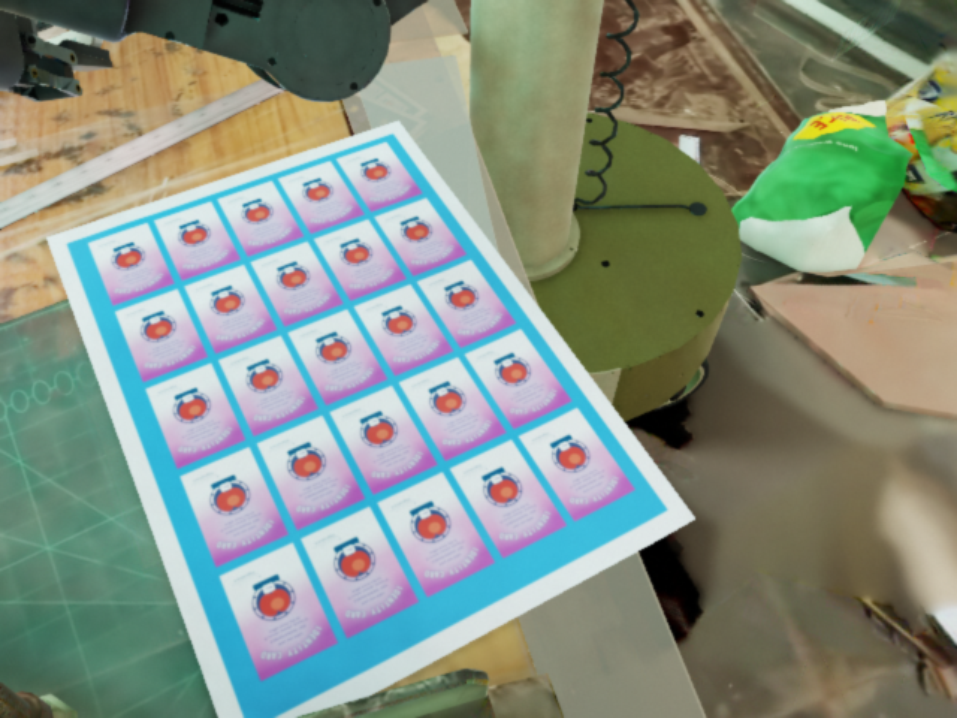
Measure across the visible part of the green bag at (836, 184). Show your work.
Real size ≈ 25.1 cm
Opposite edges: (780, 152), (887, 213)
Size in pixels = sqrt((887 - 780)^2 + (213 - 152)^2) = 123 px
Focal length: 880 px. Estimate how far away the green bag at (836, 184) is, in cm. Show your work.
Distance from the camera = focal length * real size / size in pixels = 880 * 25.1 / 123 = 179.6 cm
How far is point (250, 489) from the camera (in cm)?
62.7
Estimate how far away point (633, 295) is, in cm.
130.8
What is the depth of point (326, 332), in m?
0.71
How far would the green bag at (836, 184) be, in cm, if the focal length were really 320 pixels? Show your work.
Distance from the camera = focal length * real size / size in pixels = 320 * 25.1 / 123 = 65.3 cm
